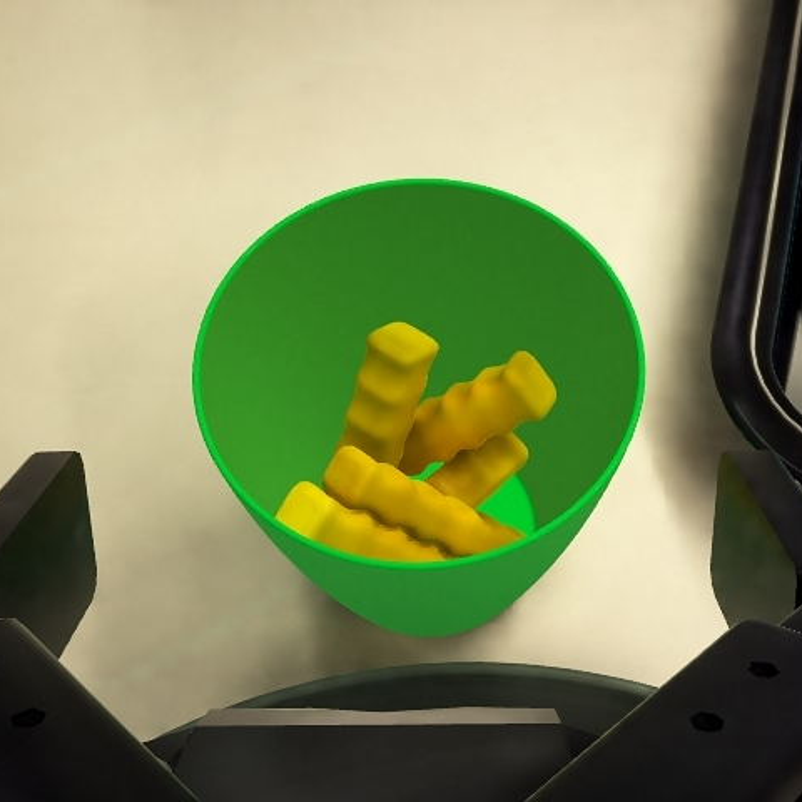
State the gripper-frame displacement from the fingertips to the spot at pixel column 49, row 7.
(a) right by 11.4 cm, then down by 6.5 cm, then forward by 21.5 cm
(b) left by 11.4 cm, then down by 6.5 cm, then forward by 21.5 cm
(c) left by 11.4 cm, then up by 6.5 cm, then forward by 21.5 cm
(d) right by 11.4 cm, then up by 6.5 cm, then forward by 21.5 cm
(c) left by 11.4 cm, then up by 6.5 cm, then forward by 21.5 cm
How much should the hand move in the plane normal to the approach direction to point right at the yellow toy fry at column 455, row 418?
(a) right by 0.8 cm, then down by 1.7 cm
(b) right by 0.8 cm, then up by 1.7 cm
(a) right by 0.8 cm, then down by 1.7 cm
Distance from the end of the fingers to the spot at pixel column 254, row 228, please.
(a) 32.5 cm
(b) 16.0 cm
(b) 16.0 cm
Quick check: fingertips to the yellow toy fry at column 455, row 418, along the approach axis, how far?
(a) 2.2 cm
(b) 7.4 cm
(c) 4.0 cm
(b) 7.4 cm
